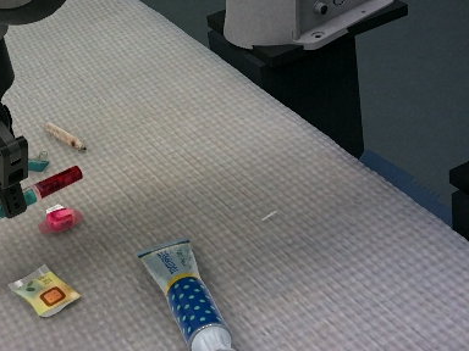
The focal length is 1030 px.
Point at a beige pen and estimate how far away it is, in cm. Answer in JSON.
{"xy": [70, 138], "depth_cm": 118.2}
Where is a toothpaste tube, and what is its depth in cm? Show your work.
Position in the image: (198, 310)
Opposite edges: (169, 308), (208, 290)
Apparent size = sqrt((208 - 169)**2 + (308 - 290)**2) = 43 px
Actual size ~ 3.6 cm
Depth = focal length * actual size / apparent size = 1030 * 3.6 / 43 = 86.2 cm
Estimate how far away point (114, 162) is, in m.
1.14
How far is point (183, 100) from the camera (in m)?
1.23
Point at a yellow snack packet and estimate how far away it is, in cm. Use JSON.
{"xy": [49, 294], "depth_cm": 94.8}
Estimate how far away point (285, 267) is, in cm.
93.4
